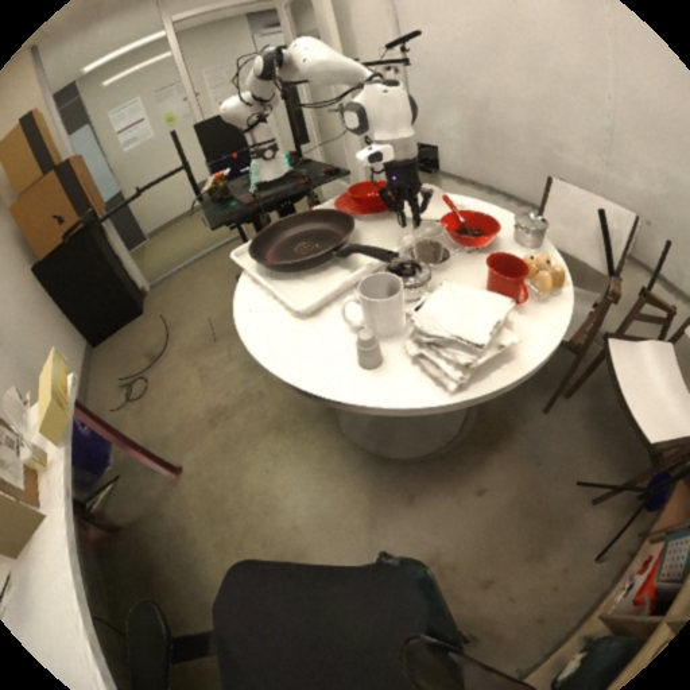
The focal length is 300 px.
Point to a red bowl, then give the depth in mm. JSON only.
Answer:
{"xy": [469, 217], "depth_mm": 761}

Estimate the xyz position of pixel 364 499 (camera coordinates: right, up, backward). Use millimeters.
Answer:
(73, -573, -1029)

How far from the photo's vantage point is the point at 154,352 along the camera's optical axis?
1.824 m

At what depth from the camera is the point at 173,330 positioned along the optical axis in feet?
6.349

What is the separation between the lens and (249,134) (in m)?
0.926

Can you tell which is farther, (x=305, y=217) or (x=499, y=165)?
(x=499, y=165)

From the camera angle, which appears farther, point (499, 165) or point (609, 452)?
point (499, 165)

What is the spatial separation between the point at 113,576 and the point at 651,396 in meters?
2.342

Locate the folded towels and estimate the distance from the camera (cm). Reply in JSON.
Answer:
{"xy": [461, 314], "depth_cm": 47.7}

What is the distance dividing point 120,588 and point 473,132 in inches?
112.49

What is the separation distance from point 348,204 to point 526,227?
0.613 m

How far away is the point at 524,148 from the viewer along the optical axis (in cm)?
103.7

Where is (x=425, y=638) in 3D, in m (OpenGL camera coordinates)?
(0.111, -0.406, -0.270)

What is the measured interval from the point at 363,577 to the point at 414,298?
0.588 m

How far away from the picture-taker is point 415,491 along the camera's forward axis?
1013 mm

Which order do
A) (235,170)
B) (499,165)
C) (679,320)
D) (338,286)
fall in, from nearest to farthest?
(338,286), (679,320), (499,165), (235,170)

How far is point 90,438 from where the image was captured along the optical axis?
1.167 meters

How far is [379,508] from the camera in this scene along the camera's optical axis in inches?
39.16

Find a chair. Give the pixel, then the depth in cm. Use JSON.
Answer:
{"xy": [635, 378], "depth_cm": 69.0}

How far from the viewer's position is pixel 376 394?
49.8cm
